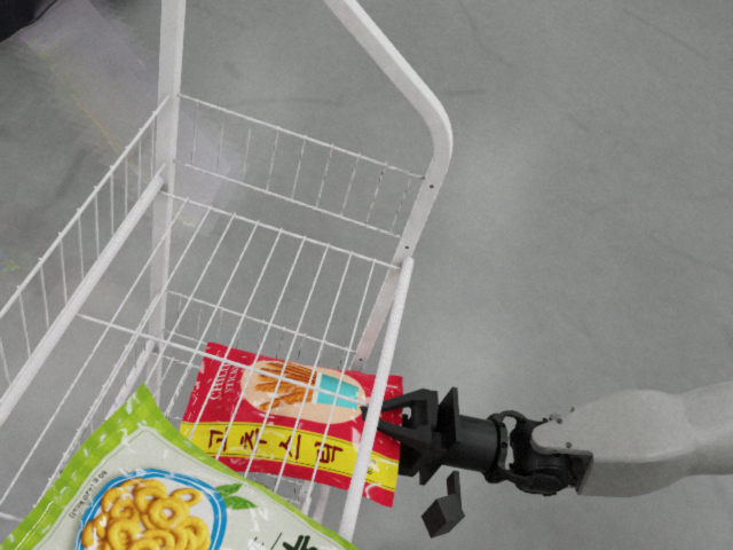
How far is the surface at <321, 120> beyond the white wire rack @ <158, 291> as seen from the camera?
approximately 1.47 m

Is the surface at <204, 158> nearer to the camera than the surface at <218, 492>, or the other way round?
the surface at <218, 492>

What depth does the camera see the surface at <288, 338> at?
approximately 1.67 m

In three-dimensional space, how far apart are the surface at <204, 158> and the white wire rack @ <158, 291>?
approximately 1.27 m

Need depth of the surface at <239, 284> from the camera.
approximately 1.74 m

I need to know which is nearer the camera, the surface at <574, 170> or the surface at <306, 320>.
the surface at <306, 320>

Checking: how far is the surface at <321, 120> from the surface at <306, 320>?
approximately 0.82 m

